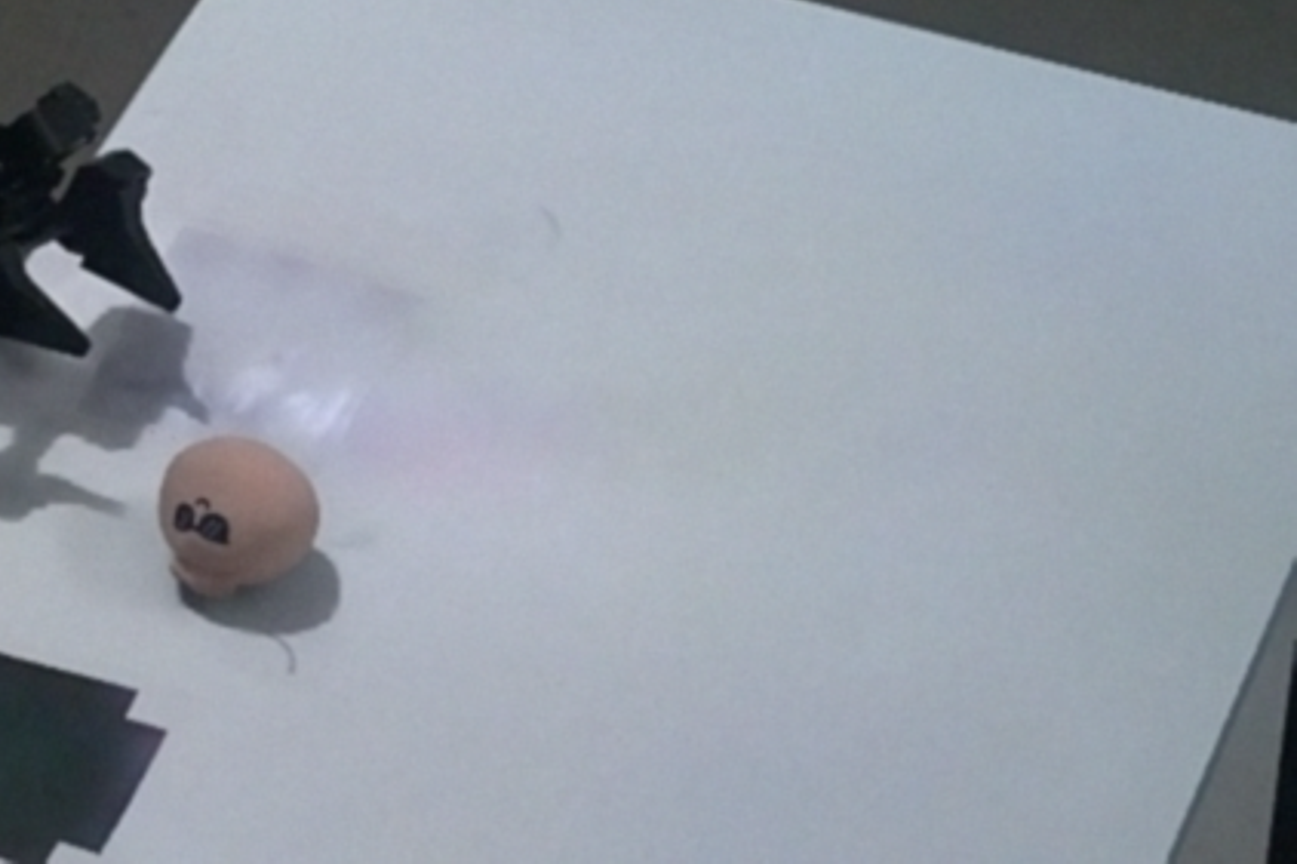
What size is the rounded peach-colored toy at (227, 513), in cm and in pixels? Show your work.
Real span ≈ 9.1 cm
Edges: (160, 528), (316, 495)
Span in the image = √((316 − 160)² + (528 − 495)²) = 159 px
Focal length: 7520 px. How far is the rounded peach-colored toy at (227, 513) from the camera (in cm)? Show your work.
Distance = focal length × real span ÷ span in the image = 7520 × 9.1 ÷ 159 = 430.4 cm
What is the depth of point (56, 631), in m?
4.241
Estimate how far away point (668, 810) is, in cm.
413.8
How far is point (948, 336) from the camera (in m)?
4.450
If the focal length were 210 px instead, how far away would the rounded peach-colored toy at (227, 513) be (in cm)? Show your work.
Distance = focal length × real span ÷ span in the image = 210 × 9.1 ÷ 159 = 12.0 cm
